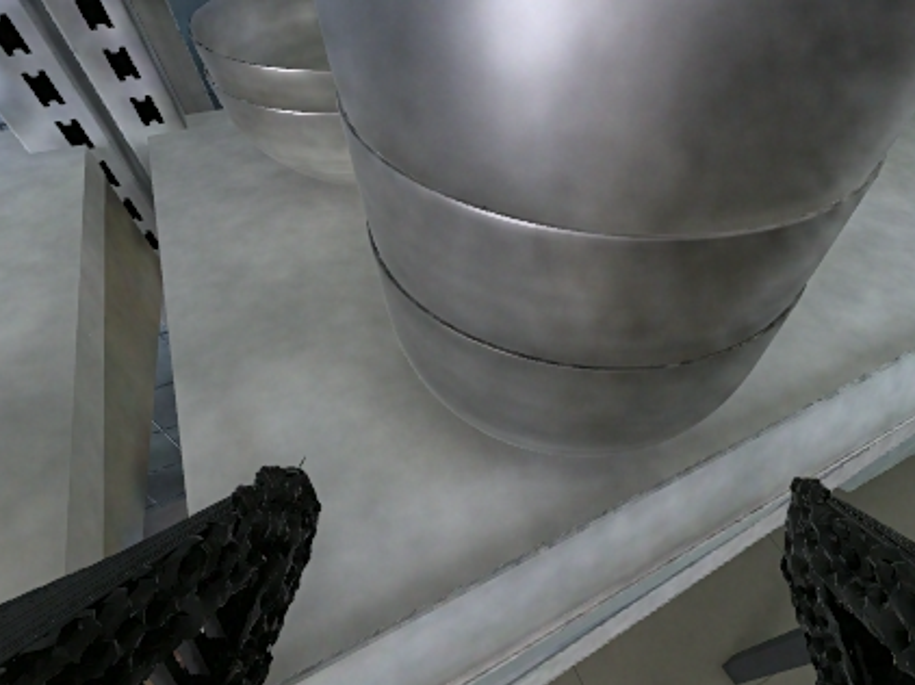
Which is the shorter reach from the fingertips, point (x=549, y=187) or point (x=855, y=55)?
point (x=549, y=187)

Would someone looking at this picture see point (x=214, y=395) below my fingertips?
no

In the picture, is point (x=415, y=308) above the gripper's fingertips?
yes

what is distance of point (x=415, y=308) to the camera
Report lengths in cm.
approx. 12.5 centimeters

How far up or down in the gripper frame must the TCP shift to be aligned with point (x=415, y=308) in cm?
up by 2.2 centimeters

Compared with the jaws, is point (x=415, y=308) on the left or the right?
left

